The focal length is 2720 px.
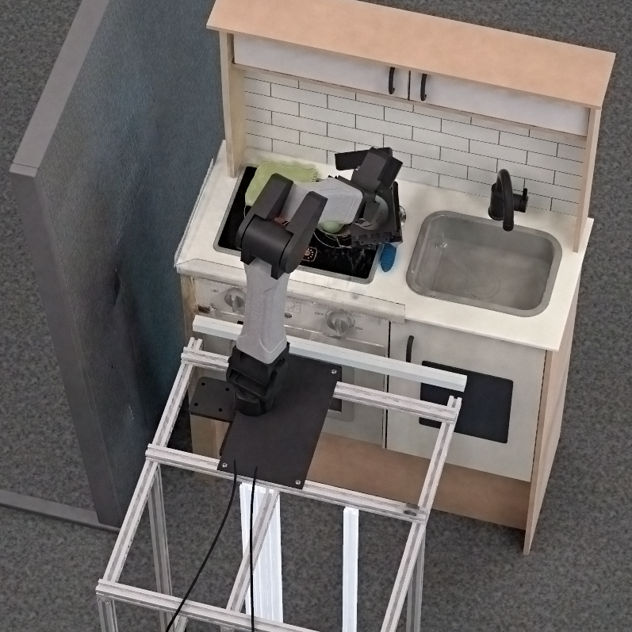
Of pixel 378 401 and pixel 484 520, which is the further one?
pixel 484 520

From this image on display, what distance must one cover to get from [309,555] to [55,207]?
99.2 cm

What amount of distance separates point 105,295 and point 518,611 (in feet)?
3.122

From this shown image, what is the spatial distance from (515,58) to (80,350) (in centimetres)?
90.0

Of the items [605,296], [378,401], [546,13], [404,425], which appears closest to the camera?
[378,401]

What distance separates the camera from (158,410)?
5.090 metres

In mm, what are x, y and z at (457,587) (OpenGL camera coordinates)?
(256, -491, -4916)

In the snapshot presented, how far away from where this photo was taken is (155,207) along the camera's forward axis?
15.839ft

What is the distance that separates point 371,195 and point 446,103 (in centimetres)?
19.9

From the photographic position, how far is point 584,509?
5.010 m

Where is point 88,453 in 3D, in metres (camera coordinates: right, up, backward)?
(-0.399, -0.242, -4.782)

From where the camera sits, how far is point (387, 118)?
4.471 meters

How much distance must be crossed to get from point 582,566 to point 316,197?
3.983 ft

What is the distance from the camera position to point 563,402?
4.985m

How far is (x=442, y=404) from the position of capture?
4.622 m

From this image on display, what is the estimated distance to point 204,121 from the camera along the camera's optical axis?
5.046 m

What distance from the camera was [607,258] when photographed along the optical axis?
533.7 centimetres

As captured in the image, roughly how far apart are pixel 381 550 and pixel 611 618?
1.420 feet

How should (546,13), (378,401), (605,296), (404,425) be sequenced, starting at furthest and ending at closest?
1. (546,13)
2. (605,296)
3. (404,425)
4. (378,401)

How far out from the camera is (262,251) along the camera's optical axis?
401.7 cm

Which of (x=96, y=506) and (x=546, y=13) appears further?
(x=546, y=13)

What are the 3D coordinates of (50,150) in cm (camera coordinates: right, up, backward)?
(-41.0, 25.6, -420.2)

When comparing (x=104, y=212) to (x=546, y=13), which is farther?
(x=546, y=13)
